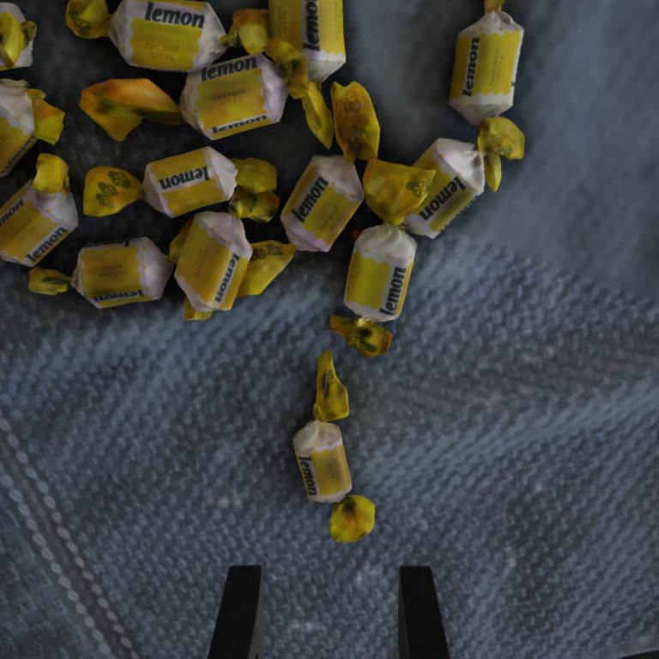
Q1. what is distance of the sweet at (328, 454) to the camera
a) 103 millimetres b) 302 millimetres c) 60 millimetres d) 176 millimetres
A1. d

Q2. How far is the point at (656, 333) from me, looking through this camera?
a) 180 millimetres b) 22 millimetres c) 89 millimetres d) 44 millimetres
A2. a

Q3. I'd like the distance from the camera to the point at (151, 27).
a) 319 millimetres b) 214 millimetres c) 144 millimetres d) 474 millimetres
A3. c

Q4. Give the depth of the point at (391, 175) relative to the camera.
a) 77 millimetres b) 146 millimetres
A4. b

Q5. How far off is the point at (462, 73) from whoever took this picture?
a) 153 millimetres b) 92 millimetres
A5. a

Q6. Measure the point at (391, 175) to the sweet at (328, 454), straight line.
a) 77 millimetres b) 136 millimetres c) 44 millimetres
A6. a

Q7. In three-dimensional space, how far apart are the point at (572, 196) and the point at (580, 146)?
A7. 13 millimetres.

